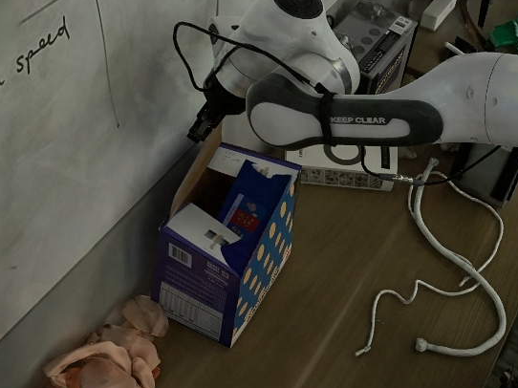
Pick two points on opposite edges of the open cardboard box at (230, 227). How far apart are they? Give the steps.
True size ≈ 34.1 cm
Opposite edges: (177, 323), (270, 155)
Size in pixels = sqrt((270 - 177)^2 + (323 - 155)^2) = 192 px
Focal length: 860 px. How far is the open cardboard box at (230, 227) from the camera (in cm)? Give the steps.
Depth = focal length * true size / size in pixels = 860 * 34.1 / 192 = 152.7 cm
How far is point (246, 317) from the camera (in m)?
1.516
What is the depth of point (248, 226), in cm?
142.8
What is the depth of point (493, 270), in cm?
173.2
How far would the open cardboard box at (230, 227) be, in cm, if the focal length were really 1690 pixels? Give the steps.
Depth = focal length * true size / size in pixels = 1690 * 34.1 / 192 = 300.2 cm
